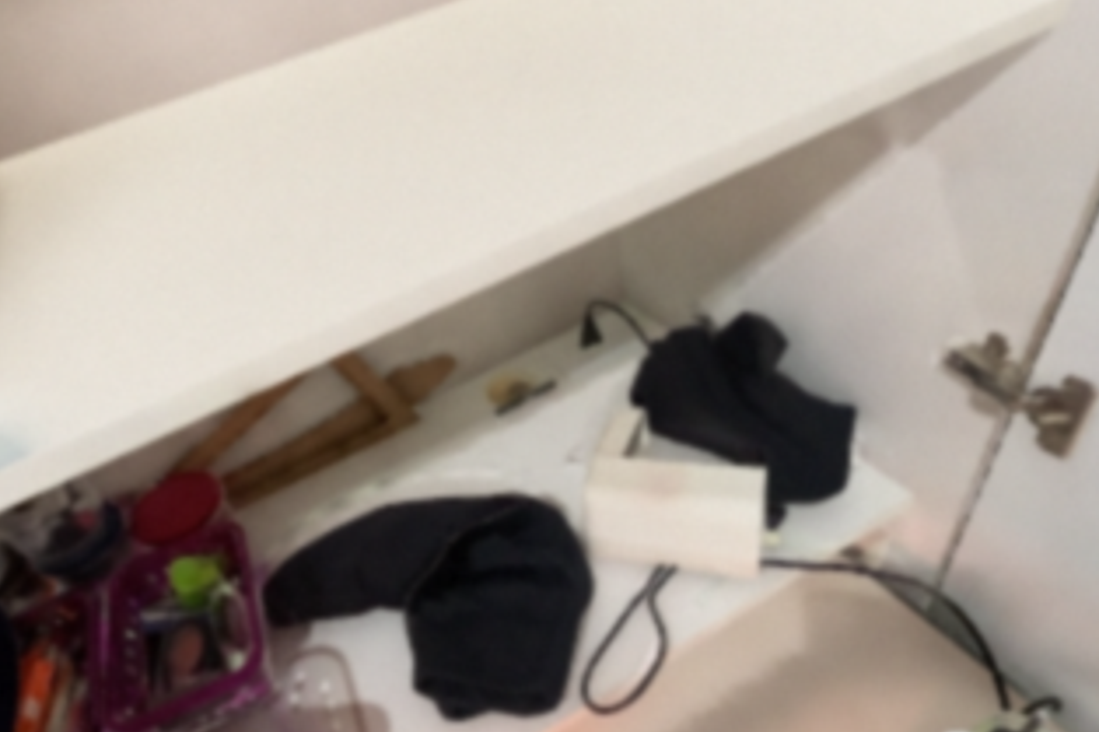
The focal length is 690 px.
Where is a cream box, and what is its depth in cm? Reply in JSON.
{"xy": [708, 530], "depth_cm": 59.0}
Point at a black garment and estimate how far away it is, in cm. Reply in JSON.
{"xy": [519, 593], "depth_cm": 59.1}
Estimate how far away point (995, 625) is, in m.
0.609
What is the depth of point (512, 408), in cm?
83.8
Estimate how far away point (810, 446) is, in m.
0.620
